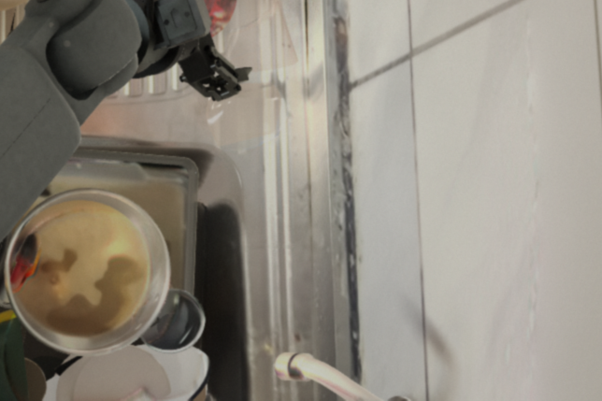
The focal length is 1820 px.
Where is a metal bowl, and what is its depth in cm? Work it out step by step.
Location: (90, 248)
Opposite edges: (87, 187), (87, 355)
Size in the image = 355 − 187 = 168 px
True size ≈ 16.3 cm
Depth = focal length × true size ÷ size in the image = 1820 × 16.3 ÷ 168 = 176.6 cm
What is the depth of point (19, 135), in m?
1.405
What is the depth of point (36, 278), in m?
1.783
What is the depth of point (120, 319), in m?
1.811
